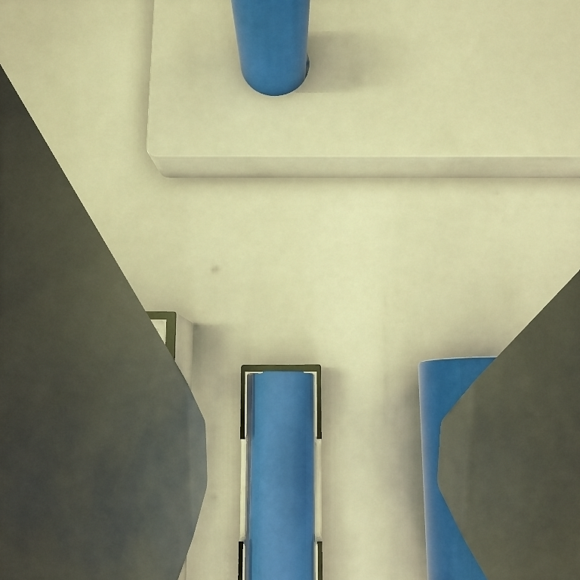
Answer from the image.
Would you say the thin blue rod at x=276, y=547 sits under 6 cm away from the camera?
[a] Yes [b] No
[b]
